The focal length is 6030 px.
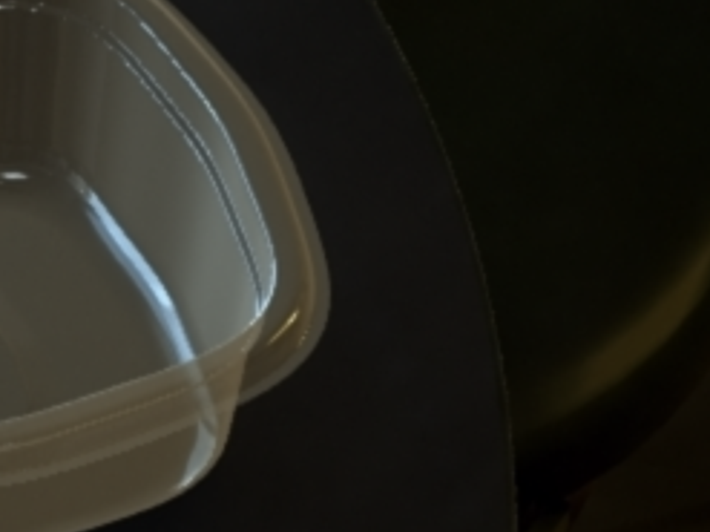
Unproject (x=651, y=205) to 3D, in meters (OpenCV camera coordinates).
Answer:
(0.092, -0.019, 1.872)

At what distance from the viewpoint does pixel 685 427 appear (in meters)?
2.46

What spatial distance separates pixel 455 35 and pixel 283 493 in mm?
586

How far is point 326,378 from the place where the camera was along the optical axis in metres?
1.38

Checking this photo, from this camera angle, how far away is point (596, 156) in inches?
74.25

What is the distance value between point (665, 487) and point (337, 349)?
105.2 cm

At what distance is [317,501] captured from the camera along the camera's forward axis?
1.35m

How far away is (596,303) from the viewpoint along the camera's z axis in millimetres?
1841

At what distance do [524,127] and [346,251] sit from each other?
0.48 meters

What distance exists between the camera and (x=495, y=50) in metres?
1.92

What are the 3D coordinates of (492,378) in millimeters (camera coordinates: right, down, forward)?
(32, 26, 1383)

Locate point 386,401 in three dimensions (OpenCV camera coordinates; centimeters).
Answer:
(0.7, 3.1, 137.6)

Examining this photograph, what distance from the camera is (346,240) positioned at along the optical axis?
141.8 centimetres

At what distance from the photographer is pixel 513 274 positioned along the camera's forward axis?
6.060ft

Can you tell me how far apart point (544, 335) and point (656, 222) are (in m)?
0.06

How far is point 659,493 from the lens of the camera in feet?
7.96
